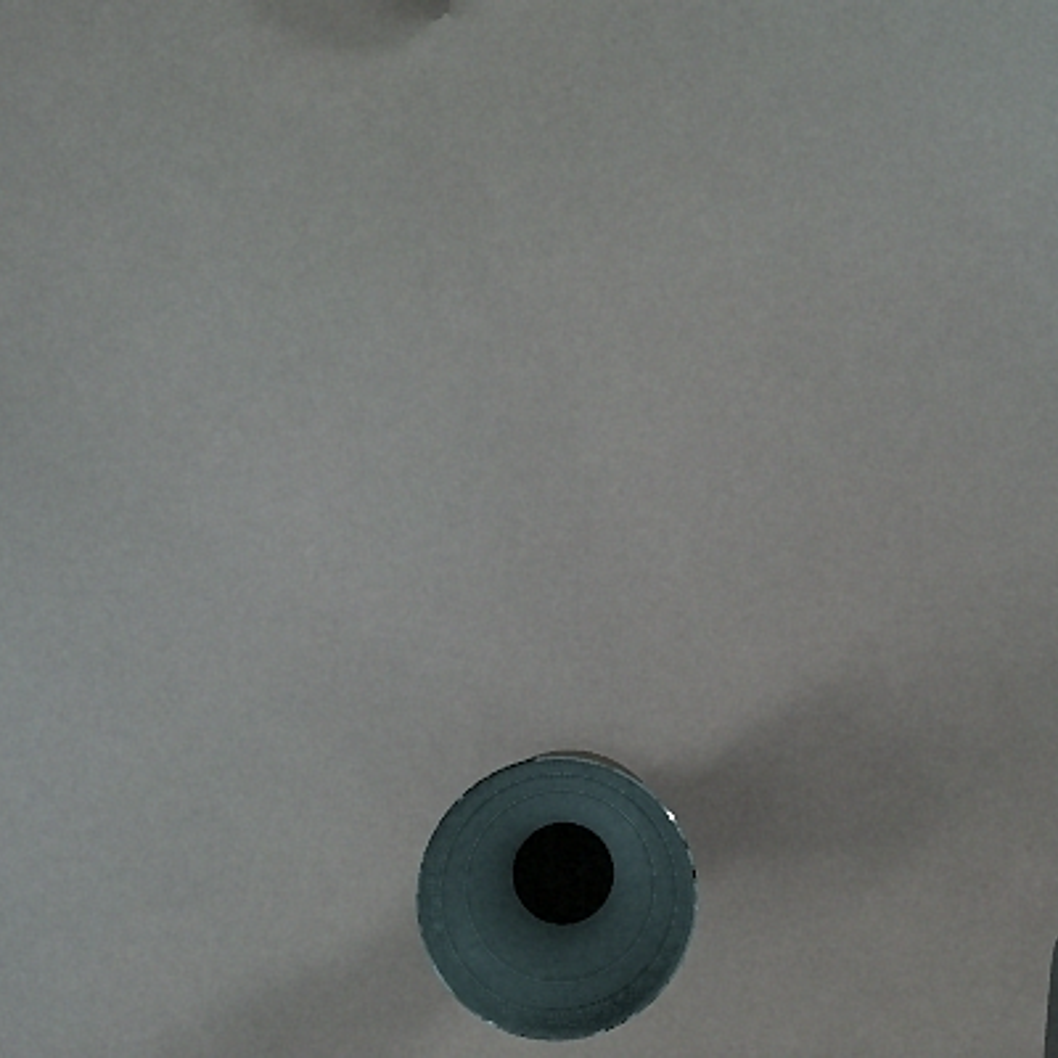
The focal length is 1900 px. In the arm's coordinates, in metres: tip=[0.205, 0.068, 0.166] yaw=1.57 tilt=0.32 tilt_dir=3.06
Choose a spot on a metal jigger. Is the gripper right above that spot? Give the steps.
Metal jigger: pixel (551, 950)
Going straight down, the gripper lands at: (555, 794)
Error right in the image ≈ 0.000 m
Error up in the image ≈ -0.030 m
Image right, in the arm's axes = (cos(yaw), sin(yaw)) = (cos(1.57), sin(1.57)) = (0.001, 1.000)
Image up, in the arm's axes = (-sin(yaw), cos(yaw)) = (-1.000, 0.001)
Move = error right · image right + error up · image up = 0.000 · (0.001, 1.000) + (-0.030) · (-1.000, 0.001) = (0.030, 0.000) m
Goal = tip + move = (0.205, 0.068) + (0.030, 0.000) = (0.235, 0.068) m
Distance to move = √(0.030² + 0.000²) = 0.030 m
Lined up (within 0.02 m)? 0.030 ≥ 0.02, so no
